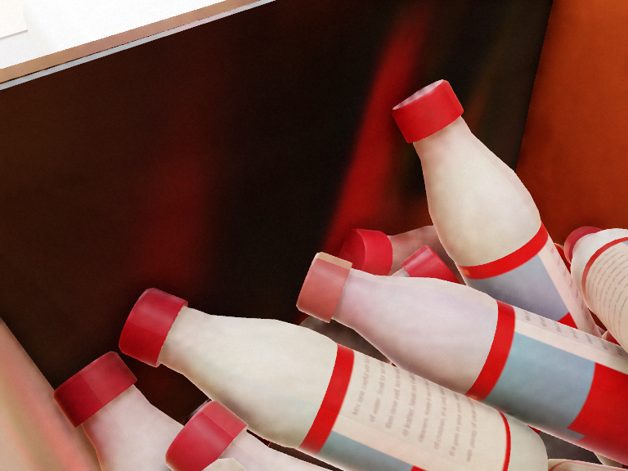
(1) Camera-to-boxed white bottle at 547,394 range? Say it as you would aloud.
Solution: one hundred eighty-seven millimetres
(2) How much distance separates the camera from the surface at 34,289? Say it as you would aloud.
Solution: one hundred sixty-seven millimetres
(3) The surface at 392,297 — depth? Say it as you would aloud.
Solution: one hundred ninety-eight millimetres
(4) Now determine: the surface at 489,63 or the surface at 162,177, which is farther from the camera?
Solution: the surface at 489,63
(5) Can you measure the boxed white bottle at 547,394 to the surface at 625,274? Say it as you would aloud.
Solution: fifty-one millimetres
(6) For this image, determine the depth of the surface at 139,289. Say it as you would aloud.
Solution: one hundred ninety-two millimetres
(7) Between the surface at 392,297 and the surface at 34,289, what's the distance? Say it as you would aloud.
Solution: one hundred nineteen millimetres
